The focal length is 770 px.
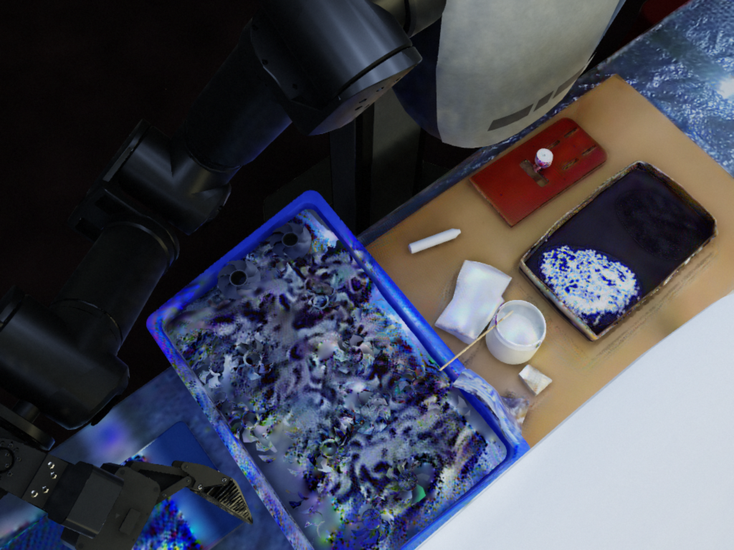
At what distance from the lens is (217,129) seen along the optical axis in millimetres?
746

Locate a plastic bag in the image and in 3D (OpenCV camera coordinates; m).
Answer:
(486, 394), at (0.146, 0.146, 0.944)

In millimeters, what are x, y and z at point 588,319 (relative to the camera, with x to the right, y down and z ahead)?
(306, 61, 1064)

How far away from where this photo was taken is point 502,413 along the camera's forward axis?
3.133ft

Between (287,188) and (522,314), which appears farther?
(287,188)

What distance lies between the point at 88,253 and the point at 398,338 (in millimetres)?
409

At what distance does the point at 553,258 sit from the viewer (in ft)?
3.605

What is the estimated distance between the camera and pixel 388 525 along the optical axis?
2.943 feet

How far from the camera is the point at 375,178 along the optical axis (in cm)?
131.3

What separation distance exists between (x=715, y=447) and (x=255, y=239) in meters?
0.706

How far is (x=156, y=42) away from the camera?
2.237 metres

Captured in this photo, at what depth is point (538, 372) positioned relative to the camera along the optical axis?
104.0 centimetres

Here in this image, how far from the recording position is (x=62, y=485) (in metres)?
0.600

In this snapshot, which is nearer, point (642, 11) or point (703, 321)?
point (703, 321)

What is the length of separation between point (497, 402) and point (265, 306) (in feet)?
1.047

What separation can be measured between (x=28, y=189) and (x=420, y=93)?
156.5 centimetres

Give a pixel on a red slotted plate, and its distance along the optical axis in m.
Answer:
(512,181), 1.168 m

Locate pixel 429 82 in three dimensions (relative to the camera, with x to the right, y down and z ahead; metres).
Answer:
(0.061, -0.189, 0.756)
